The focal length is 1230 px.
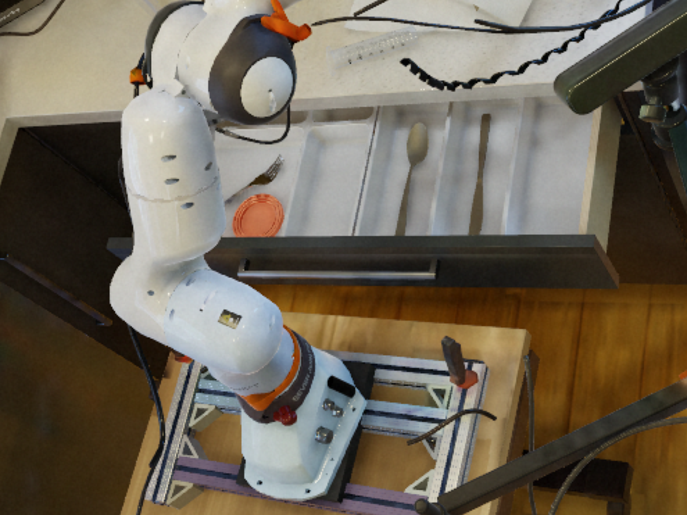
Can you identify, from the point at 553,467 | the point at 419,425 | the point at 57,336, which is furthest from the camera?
the point at 57,336

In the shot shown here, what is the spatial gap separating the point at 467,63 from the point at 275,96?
532 mm

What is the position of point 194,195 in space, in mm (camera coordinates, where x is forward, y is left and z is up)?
(1407, 170, 71)

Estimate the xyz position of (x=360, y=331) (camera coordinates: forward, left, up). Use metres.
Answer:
(1.894, -0.026, -0.113)

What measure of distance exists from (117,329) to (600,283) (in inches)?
43.81

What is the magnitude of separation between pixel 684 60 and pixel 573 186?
1.287ft

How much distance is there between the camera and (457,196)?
1.907m

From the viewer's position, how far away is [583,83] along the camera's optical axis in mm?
1041

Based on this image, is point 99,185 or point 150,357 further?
point 150,357

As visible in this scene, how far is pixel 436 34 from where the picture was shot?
1847 millimetres

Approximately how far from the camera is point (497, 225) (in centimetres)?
185.5

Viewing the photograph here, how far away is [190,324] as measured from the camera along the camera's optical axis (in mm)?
1482

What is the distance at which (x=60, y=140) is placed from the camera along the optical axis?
7.465 feet

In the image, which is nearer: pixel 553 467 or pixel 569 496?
pixel 553 467

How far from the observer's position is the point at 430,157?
1958 mm

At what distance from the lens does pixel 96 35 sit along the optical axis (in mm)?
2161

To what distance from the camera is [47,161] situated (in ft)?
7.557

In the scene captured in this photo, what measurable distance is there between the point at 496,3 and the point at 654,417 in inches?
35.75

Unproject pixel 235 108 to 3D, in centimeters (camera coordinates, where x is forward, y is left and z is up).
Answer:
(133.9, 11.8, 16.2)

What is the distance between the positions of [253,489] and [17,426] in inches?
23.64

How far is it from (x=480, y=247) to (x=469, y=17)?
0.360 metres

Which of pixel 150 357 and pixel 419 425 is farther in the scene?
pixel 150 357

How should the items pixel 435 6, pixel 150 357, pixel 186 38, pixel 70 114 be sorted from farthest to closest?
pixel 150 357 > pixel 70 114 > pixel 435 6 > pixel 186 38
